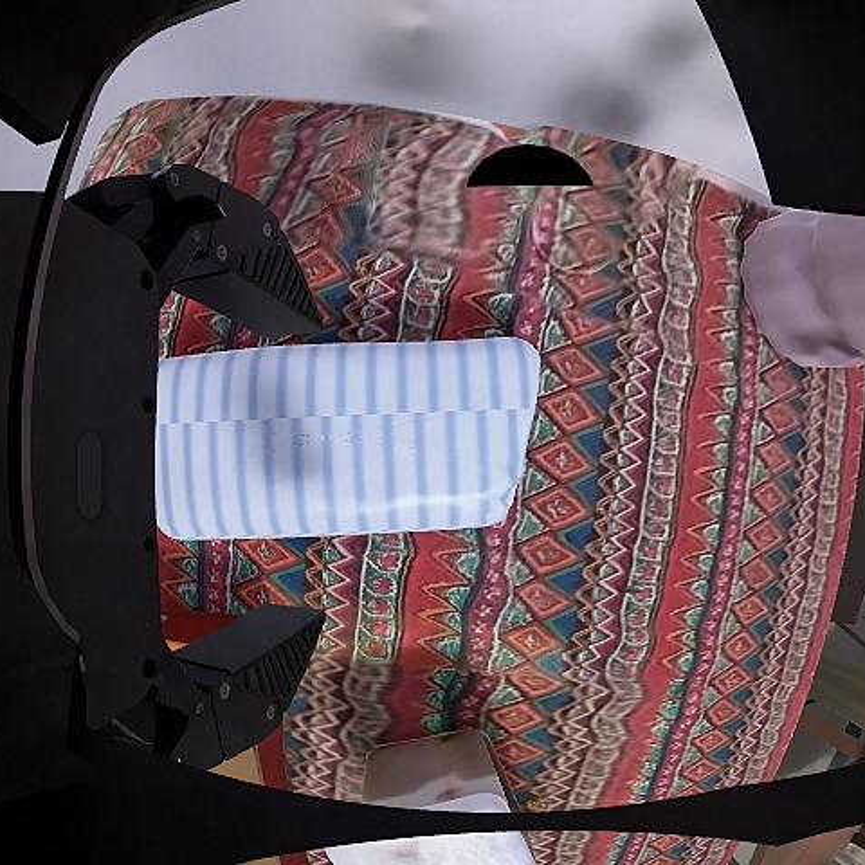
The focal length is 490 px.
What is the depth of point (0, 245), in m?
0.038
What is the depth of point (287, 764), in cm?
30.7
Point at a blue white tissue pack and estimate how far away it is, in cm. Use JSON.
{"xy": [336, 464], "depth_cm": 24.8}
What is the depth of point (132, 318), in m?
0.066
